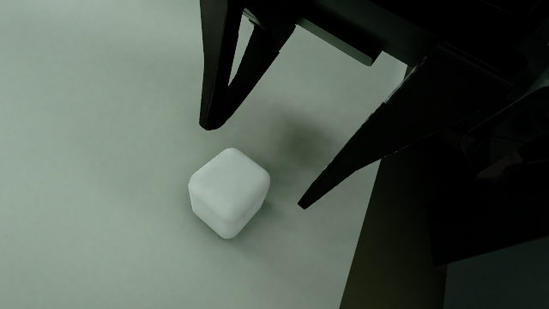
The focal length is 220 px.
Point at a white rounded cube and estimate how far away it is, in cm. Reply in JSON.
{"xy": [222, 204], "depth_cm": 9.9}
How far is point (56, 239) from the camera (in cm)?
11.0
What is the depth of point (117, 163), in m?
0.140
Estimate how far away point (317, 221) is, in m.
0.146
